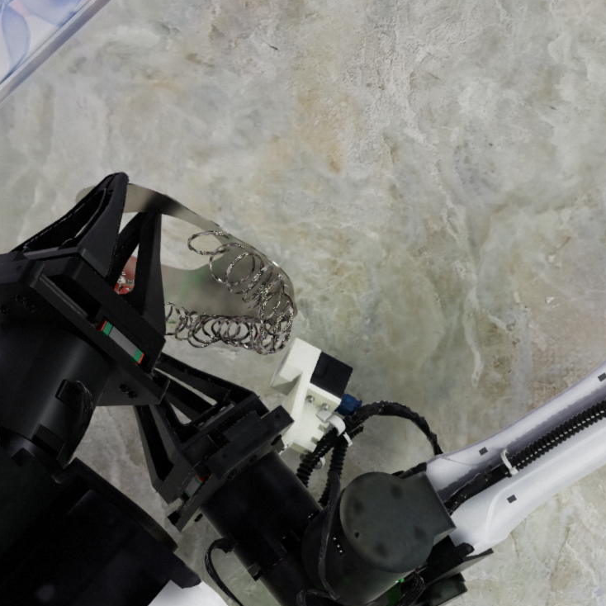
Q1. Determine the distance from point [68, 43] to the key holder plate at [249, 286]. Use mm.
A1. about 592 millimeters

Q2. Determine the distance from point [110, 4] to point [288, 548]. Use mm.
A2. about 639 millimeters

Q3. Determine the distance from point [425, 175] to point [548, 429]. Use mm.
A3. about 416 millimeters

